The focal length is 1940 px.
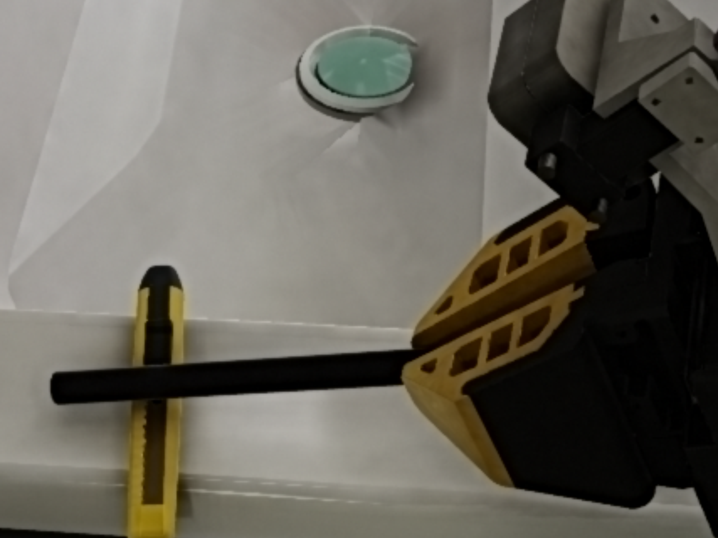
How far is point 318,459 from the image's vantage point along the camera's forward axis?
563 mm

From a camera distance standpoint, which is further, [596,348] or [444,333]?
[444,333]

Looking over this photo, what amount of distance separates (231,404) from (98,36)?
35.1 centimetres

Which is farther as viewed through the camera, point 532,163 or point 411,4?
point 411,4

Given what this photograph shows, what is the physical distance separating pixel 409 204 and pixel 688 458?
36.2 cm

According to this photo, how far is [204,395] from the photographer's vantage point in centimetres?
55.6

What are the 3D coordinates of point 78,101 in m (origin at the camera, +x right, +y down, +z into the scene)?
(-0.123, -0.074, 0.852)

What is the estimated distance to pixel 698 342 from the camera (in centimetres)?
46.5

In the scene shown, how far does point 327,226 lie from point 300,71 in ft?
0.34

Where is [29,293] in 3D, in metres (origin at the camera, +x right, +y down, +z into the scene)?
(-0.130, 0.009, 0.761)

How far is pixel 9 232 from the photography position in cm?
77.7

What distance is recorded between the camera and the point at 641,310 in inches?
18.54

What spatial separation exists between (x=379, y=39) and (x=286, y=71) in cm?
4.5

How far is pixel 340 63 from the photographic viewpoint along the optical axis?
88.6cm

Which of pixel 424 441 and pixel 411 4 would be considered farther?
pixel 411 4

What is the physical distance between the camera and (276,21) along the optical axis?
3.037ft

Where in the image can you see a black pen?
[103,390]

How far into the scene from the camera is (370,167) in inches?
33.20
